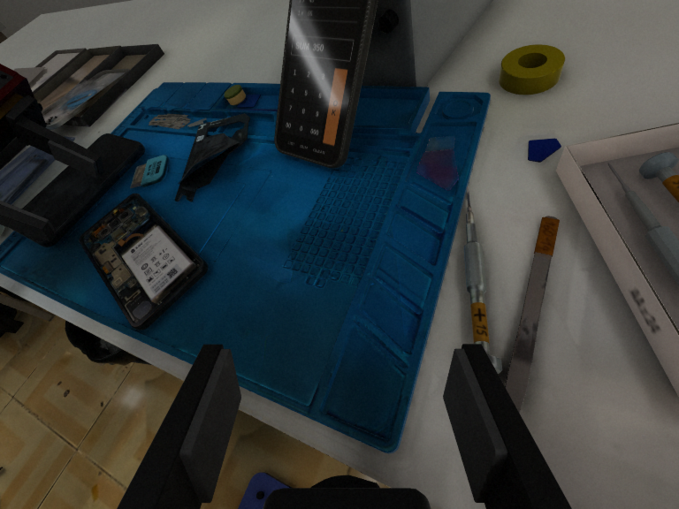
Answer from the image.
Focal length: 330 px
The image puts the screwdriver at (x=472, y=254) at a depth of 21.0 cm.
In camera coordinates, the black rectangular tray at (x=132, y=61) has a depth of 55.9 cm.
Looking at the black phone at (x=319, y=26) and the point at (x=443, y=249), what sits nearer the lens is the point at (x=443, y=249).
